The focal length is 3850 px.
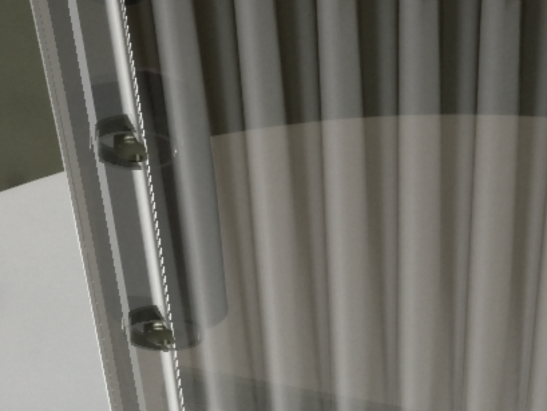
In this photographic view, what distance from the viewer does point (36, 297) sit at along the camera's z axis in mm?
1355

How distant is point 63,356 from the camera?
1.346 m

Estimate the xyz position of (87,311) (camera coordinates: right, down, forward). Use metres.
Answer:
(-0.065, 0.037, 1.353)

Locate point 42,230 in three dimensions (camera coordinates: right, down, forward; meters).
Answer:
(-0.082, 0.009, 1.366)

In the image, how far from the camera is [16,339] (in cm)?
134.9

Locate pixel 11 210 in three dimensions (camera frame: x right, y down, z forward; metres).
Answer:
(-0.093, 0.002, 1.369)

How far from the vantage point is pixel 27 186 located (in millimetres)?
1373

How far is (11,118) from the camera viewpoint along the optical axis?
2.193 metres

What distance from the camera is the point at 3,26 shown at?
7.271 ft

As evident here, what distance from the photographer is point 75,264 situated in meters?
1.360

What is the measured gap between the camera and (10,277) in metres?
1.359

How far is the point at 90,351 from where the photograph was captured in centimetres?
134.7
